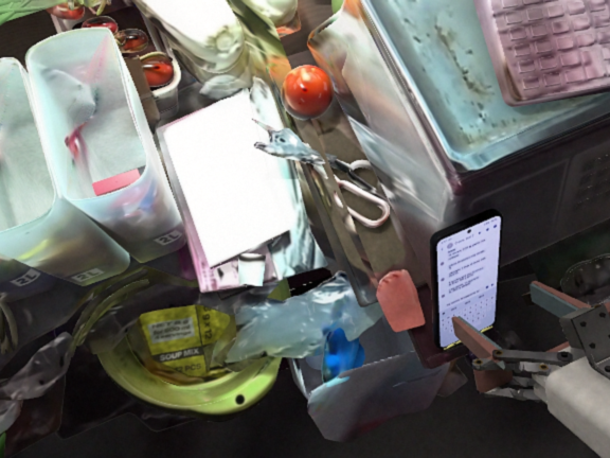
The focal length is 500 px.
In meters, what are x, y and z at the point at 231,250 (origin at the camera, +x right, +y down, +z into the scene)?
(-0.089, 0.026, 0.601)

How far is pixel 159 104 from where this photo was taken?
64.7 cm

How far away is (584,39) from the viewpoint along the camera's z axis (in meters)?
0.45

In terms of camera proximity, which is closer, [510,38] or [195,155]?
[510,38]

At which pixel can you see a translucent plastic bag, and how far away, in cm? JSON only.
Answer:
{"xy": [257, 337], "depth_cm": 63.9}

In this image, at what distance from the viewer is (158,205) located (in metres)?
0.49

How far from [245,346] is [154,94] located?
33.5cm

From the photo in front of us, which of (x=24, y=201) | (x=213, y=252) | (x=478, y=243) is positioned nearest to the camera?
(x=478, y=243)

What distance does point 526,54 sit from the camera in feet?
1.45

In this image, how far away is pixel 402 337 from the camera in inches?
31.83

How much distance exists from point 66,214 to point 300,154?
0.871ft

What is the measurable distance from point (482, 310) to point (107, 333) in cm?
44.6

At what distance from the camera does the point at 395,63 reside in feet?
1.45

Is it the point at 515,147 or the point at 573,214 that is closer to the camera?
the point at 515,147

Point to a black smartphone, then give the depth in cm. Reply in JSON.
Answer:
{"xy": [471, 243], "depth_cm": 48.7}

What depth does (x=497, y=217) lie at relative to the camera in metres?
0.48

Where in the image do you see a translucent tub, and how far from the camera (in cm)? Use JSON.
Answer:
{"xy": [4, 191], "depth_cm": 48.3}

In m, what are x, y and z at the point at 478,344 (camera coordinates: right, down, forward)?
(0.145, 0.097, 0.436)

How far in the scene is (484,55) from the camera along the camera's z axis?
460mm

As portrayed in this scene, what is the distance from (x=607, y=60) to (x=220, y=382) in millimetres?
571
